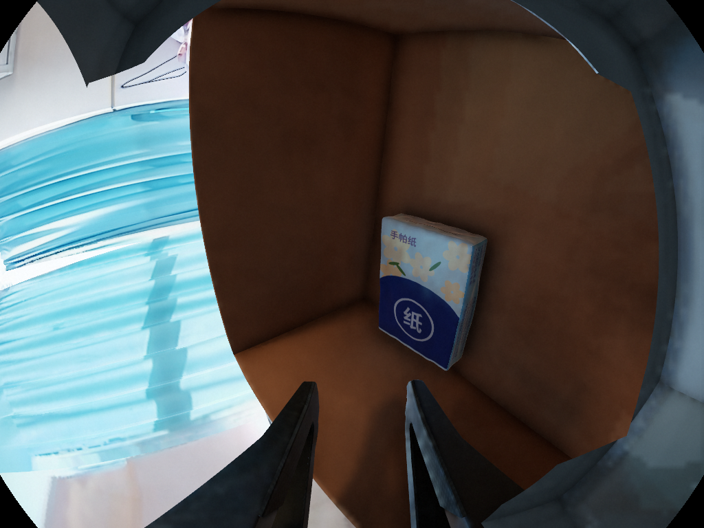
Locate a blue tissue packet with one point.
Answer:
(424, 282)

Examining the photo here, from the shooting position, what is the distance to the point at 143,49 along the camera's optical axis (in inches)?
0.37

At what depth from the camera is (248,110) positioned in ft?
0.329

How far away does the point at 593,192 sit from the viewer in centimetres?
7.7

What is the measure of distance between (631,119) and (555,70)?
35 mm

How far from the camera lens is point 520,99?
8.7cm

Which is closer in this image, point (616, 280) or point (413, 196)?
point (616, 280)

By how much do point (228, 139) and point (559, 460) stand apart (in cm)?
23.1

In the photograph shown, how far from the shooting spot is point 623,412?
2.95 inches

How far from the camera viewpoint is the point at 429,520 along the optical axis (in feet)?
0.202

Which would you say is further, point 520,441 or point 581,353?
point 520,441

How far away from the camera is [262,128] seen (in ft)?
0.356

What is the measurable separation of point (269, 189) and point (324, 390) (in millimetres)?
110

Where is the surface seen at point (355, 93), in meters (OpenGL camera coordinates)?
(0.002, 0.086, -0.125)

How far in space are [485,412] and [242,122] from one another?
0.190 m

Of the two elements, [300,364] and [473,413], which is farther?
[300,364]

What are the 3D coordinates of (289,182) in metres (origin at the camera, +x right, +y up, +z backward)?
(-0.030, 0.039, -0.130)

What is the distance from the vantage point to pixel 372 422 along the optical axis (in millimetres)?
131
